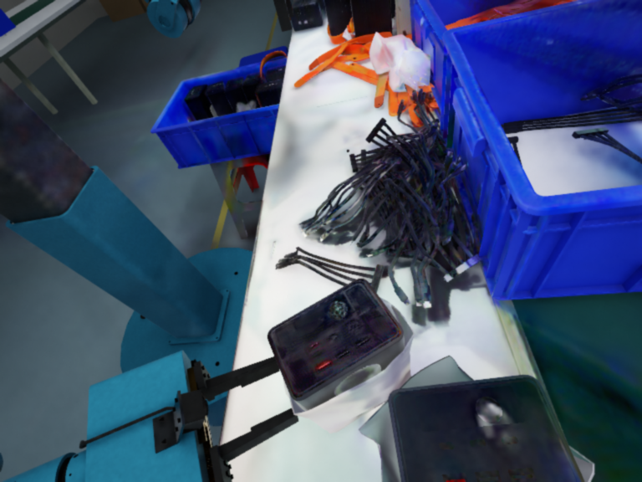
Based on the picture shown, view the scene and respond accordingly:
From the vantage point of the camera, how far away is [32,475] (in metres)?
0.26

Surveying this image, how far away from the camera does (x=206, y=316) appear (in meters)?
0.96

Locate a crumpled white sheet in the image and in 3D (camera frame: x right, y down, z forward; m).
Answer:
(397, 53), at (0.179, -0.436, 0.760)

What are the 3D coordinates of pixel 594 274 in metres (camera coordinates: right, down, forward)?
(0.300, 0.036, 0.357)

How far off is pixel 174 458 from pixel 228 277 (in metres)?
0.90

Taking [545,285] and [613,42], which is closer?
[545,285]

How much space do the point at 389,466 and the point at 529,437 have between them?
120 mm

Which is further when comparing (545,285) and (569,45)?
(569,45)

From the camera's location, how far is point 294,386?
259 millimetres

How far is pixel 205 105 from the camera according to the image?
4.343ft

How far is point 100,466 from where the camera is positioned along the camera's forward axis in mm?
257

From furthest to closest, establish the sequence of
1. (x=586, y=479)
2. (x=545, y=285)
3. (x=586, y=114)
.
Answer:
(x=586, y=114) → (x=545, y=285) → (x=586, y=479)

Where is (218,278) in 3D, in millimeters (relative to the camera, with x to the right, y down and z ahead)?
(-358, 130, 1138)

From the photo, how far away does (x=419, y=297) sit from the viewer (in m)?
0.41

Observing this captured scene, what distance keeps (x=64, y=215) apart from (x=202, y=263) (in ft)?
2.09

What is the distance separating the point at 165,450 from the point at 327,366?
0.483ft

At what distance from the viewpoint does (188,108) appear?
1378 millimetres

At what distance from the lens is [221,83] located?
131.2 cm
